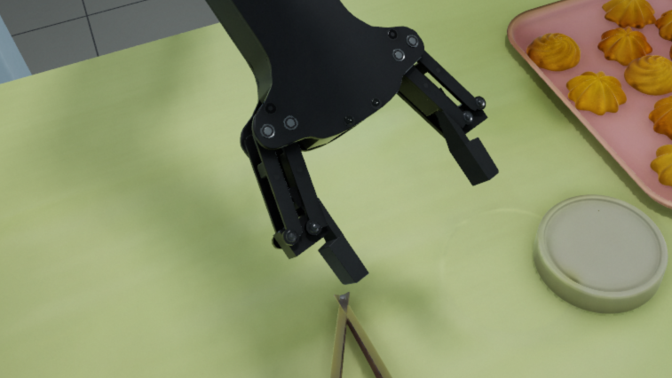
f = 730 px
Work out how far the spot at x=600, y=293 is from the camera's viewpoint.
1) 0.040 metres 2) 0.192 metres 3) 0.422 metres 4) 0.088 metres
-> 3) 0.422 metres
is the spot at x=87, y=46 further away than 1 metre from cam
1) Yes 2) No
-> 1) Yes
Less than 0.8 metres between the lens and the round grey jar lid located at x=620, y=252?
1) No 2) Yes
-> 2) Yes
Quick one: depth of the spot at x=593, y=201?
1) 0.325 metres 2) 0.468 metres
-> 2) 0.468 metres
